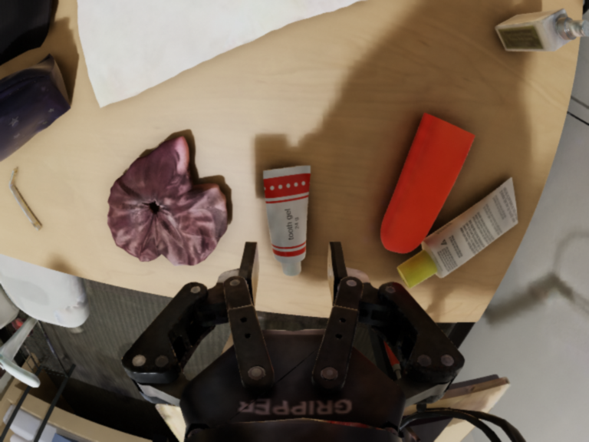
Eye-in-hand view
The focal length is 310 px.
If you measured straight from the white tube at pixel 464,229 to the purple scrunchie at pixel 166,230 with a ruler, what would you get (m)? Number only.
0.231
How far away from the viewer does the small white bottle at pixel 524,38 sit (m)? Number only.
0.139
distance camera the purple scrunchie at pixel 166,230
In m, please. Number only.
0.220
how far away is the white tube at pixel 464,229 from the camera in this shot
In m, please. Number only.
0.215
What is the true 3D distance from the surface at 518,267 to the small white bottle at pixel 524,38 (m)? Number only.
1.202
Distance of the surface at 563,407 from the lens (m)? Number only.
0.597
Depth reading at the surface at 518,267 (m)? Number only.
1.014
